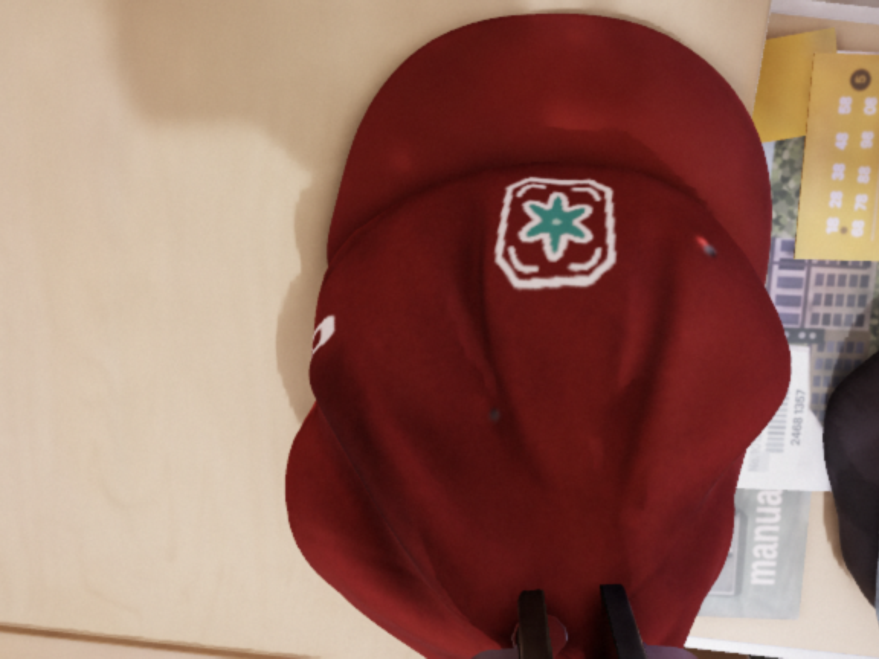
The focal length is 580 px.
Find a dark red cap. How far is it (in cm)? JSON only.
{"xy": [461, 472], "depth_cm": 17.8}
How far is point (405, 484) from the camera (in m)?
0.16
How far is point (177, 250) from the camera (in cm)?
26.5
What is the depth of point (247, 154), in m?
0.26
